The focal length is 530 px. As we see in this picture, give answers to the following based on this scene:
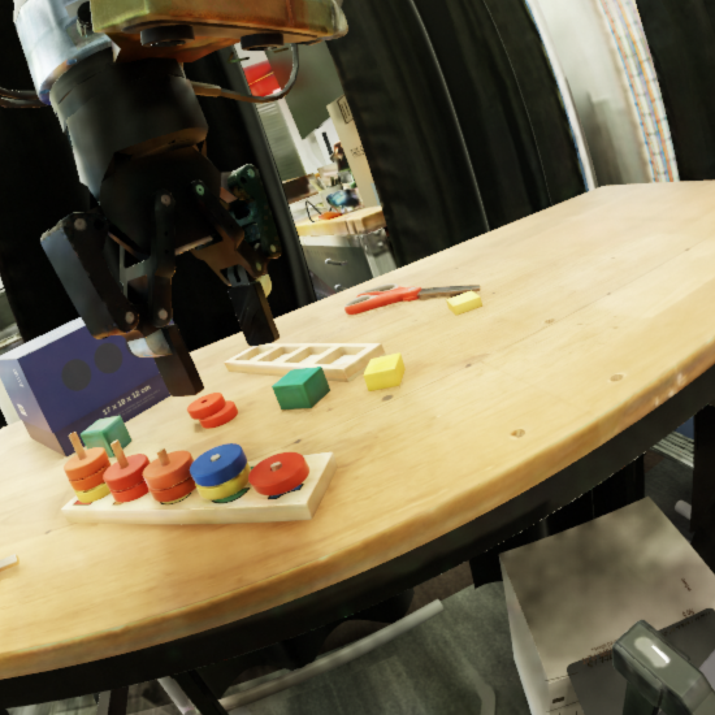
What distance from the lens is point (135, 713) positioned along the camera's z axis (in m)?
1.085

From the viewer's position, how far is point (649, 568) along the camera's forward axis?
74.1 centimetres

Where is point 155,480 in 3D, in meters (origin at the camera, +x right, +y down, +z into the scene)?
(-0.128, 0.081, 0.320)

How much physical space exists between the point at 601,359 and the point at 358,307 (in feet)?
1.202

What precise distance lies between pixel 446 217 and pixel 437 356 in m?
0.550

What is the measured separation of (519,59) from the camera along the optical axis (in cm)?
94.6

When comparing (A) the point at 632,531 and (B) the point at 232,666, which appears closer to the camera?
(A) the point at 632,531

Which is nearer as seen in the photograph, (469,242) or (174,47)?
(174,47)

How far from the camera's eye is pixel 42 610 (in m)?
0.255

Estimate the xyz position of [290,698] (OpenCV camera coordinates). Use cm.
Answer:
(-12.1, 80.8, 107.7)

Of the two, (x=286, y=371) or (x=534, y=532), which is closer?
(x=286, y=371)

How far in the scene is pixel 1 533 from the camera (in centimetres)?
36.3

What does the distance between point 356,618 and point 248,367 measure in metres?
0.952

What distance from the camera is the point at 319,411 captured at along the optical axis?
430 mm

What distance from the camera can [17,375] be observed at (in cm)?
49.4

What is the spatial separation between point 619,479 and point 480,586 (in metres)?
0.438

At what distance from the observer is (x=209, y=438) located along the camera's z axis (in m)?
0.445

